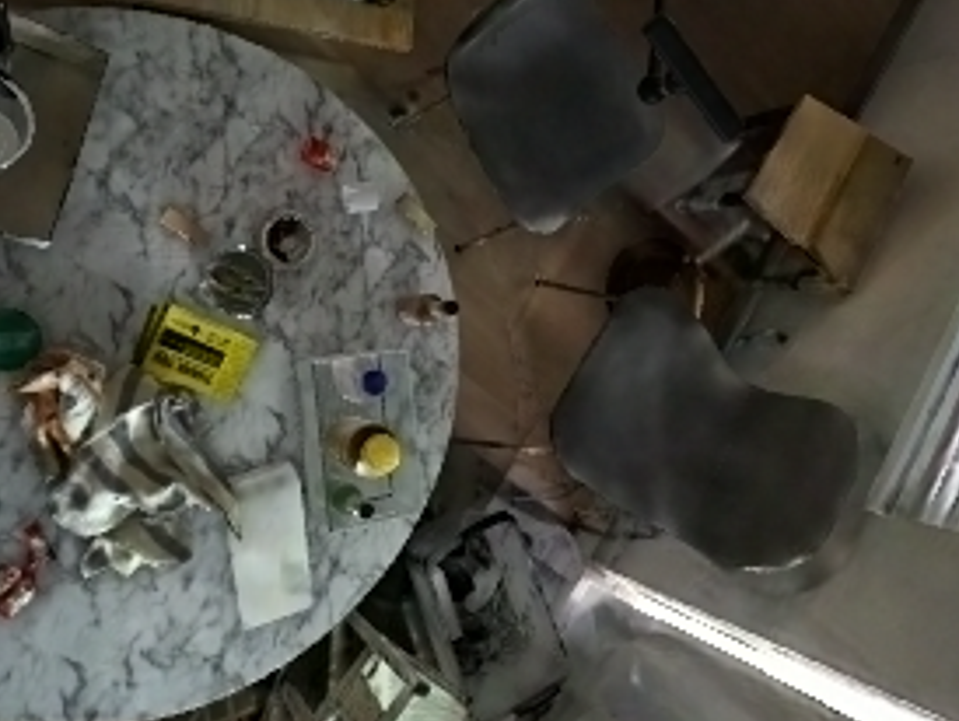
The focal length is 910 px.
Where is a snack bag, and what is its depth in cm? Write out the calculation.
Location: (64, 376)
Opposite edges: (7, 388), (86, 428)
Span in the image = sqrt((86 - 7)^2 + (428 - 388)^2) = 89 px
True span ≈ 11.5 cm
Distance from the camera = focal length * true span / span in the image = 910 * 11.5 / 89 = 117.6 cm
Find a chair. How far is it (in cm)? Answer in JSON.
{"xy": [705, 435], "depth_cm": 217.2}
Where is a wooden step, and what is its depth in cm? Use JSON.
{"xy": [775, 197], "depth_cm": 247.1}
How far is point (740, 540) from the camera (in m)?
1.981
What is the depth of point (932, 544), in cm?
180.4
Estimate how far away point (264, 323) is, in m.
1.416
